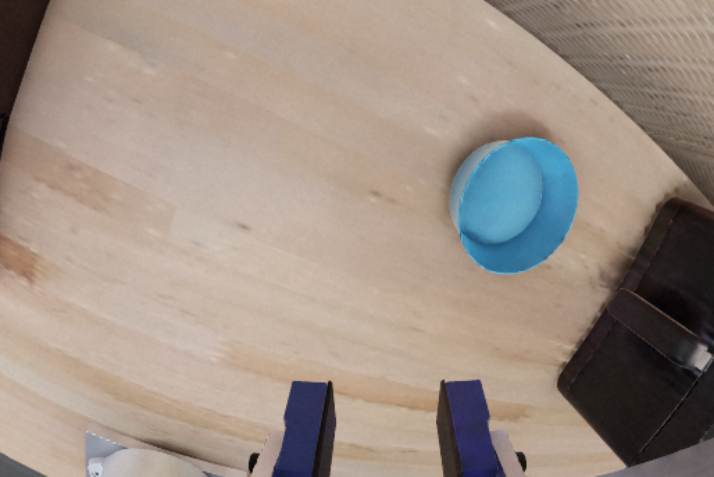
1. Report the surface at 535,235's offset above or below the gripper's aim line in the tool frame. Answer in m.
down by 0.042 m
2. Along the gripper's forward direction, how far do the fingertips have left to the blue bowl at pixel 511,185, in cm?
approx. 25.5 cm
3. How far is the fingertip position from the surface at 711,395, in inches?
approx. 14.8 in
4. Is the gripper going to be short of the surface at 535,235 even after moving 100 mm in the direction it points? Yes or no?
yes
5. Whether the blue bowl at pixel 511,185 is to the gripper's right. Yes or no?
yes
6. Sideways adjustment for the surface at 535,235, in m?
right by 0.141 m
